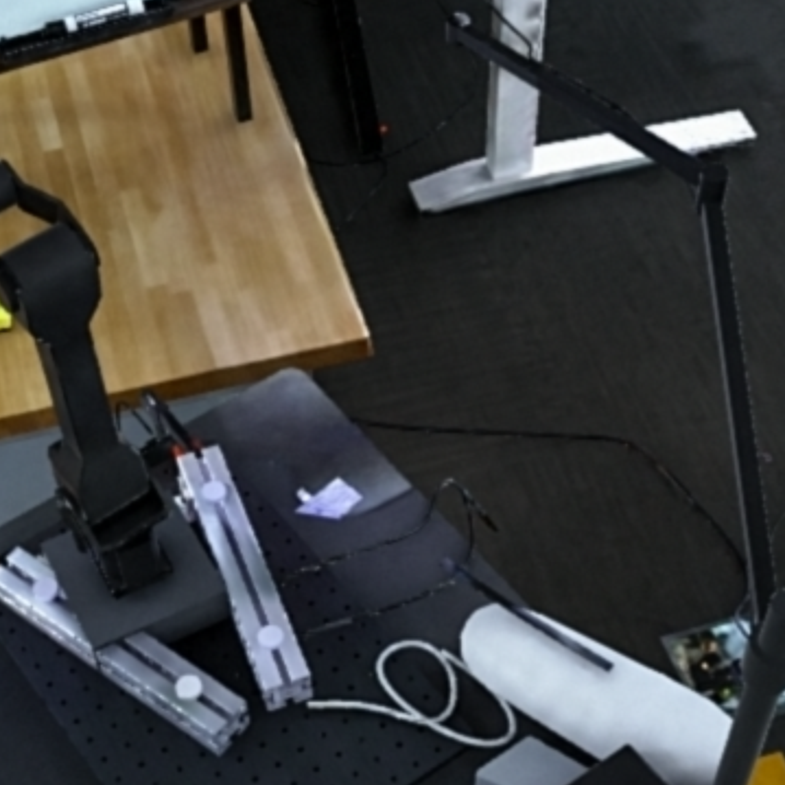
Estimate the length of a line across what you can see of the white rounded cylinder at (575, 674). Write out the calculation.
Actual size ≈ 8.8 cm
Endpoints: (548, 726), (594, 641)
Apparent size = √((594 - 548)² + (726 - 641)²) = 97 px
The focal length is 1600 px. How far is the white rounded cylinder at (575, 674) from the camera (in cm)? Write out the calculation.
Depth = focal length × actual size / apparent size = 1600 × 8.8 / 97 = 145.2 cm
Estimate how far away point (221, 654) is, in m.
1.549
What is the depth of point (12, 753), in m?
1.511
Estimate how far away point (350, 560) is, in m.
1.622
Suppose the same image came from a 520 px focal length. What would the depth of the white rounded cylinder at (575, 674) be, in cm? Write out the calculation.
Depth = focal length × actual size / apparent size = 520 × 8.8 / 97 = 47.2 cm
